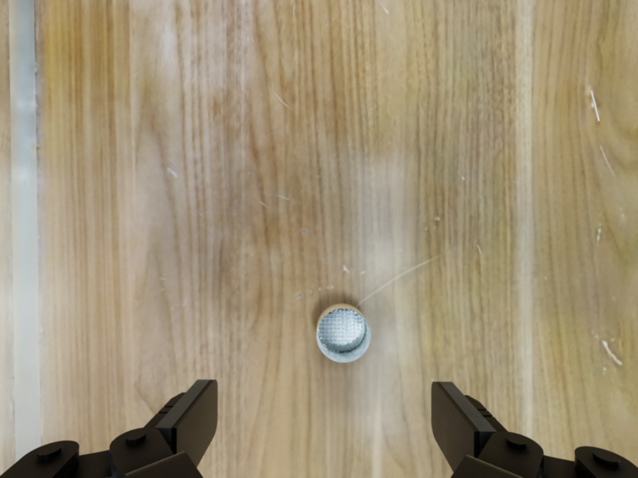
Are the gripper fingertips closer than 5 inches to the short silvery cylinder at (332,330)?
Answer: Yes
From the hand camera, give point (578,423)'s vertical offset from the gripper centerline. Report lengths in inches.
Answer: Looking through the wrist camera, the vertical separation between the gripper's forward line and point (578,423) is 2.5 inches down.
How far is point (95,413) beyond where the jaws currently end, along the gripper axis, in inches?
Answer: The approach-axis offset between the TCP and point (95,413) is 3.7 inches.
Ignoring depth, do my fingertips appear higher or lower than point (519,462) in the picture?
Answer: The fingertips are higher in the picture.
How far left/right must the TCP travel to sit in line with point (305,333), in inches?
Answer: The off-center distance of point (305,333) from the gripper centerline is 0.5 inches to the left.
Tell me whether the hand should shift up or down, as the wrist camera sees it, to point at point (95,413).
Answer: Judging by the wrist camera, the tool tip reaches alignment with point (95,413) by moving down.
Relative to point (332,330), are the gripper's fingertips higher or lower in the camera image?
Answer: In the camera image, the gripper's fingertips appear lower than point (332,330).
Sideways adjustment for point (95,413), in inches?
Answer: The TCP must translate sideways to align with point (95,413), by 6.4 inches to the left.
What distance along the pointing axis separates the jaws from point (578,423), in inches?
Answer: In the gripper's forward direction, the gap from the tips to point (578,423) measures 3.8 inches.
